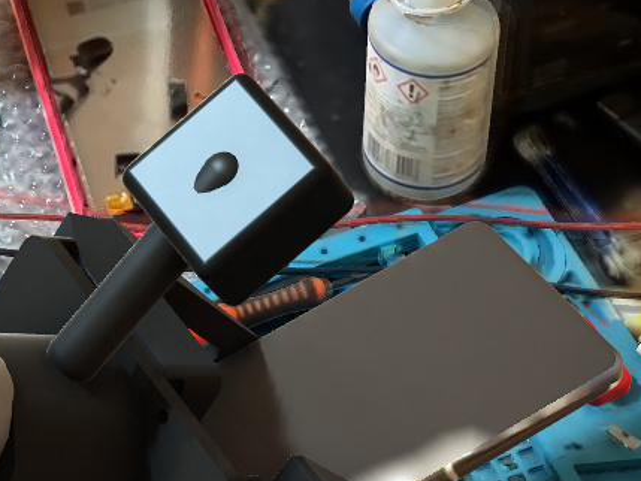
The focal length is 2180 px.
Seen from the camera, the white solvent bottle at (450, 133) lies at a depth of 790 millimetres.
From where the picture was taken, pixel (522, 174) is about 829 millimetres away.
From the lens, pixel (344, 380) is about 655 millimetres away.
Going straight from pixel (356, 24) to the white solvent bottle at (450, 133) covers 104 millimetres.
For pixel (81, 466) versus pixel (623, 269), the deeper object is pixel (623, 269).
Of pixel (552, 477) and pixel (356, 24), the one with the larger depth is pixel (356, 24).
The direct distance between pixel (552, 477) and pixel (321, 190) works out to 248 millimetres.
